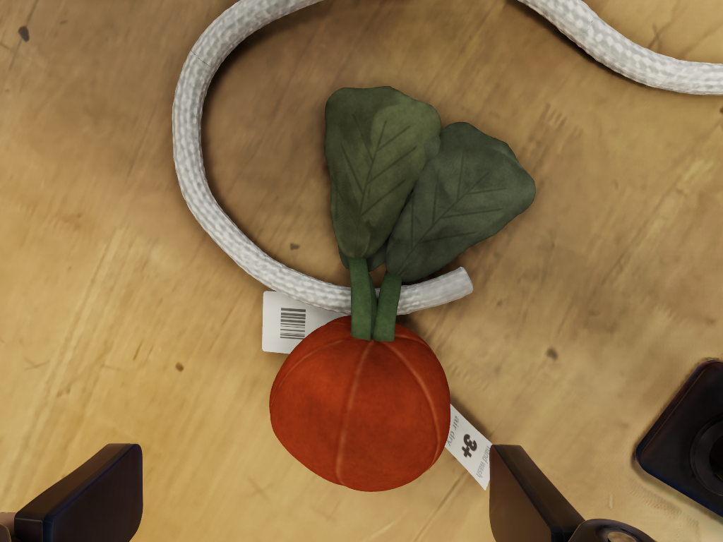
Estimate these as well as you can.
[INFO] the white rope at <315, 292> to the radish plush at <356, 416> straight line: 7cm
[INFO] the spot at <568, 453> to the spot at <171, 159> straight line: 26cm
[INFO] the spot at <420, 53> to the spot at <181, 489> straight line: 27cm
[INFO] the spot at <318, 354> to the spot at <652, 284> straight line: 17cm
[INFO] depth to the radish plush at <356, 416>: 18cm
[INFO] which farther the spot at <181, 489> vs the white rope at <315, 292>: The spot at <181, 489>
